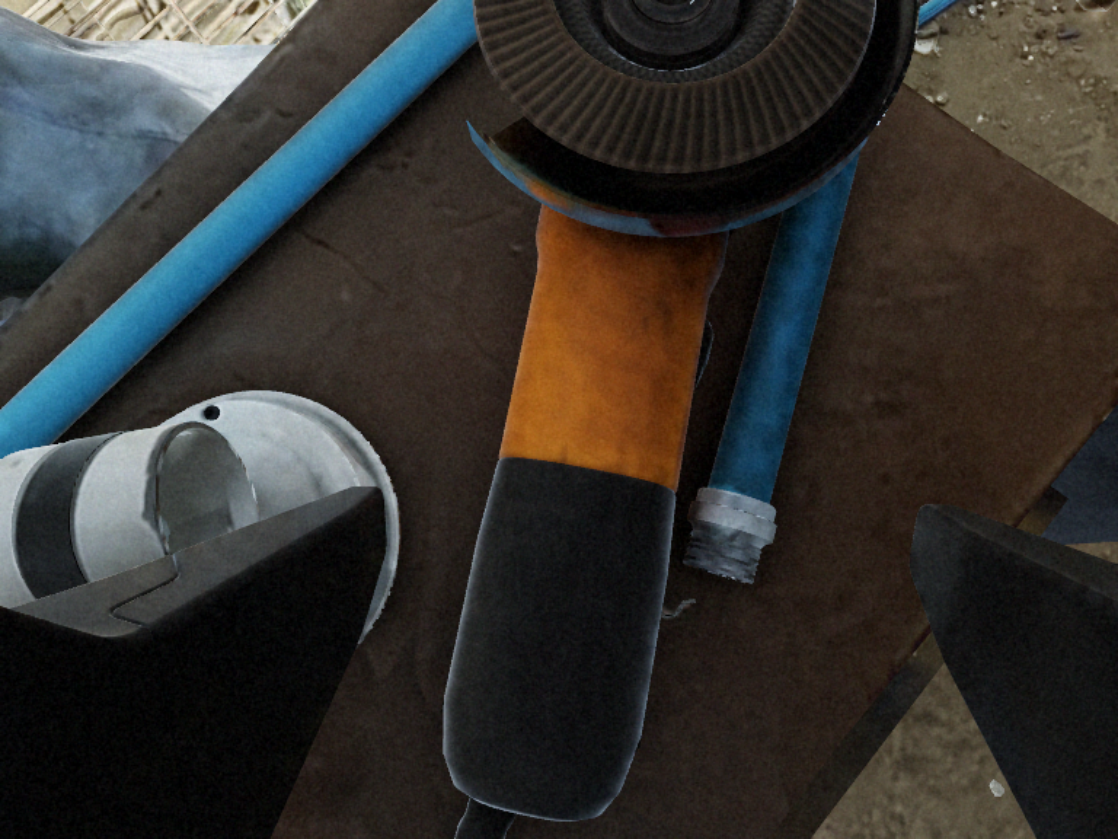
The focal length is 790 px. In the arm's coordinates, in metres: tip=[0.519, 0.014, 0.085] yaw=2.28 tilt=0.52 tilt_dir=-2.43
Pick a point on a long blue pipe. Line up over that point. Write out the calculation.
Long blue pipe: pixel (25, 430)
Spot straight below the gripper: (621, 551)
Error right in the image ≈ -0.212 m
Error up in the image ≈ 0.037 m
Image right, in the arm's axes = (cos(yaw), sin(yaw)) = (cos(2.28), sin(2.28)) = (-0.651, 0.759)
Image up, in the arm's axes = (-sin(yaw), cos(yaw)) = (-0.759, -0.651)
Move = error right · image right + error up · image up = -0.212 · (-0.651, 0.759) + 0.037 · (-0.759, -0.651) = (0.110, -0.185) m
New position = tip + move = (0.519, 0.014) + (0.110, -0.185) = (0.629, -0.171) m
Distance to move = √(0.110² + (-0.185)²) = 0.215 m
Already lined up (within 0.02 m)? 0.215 ≥ 0.02, so no
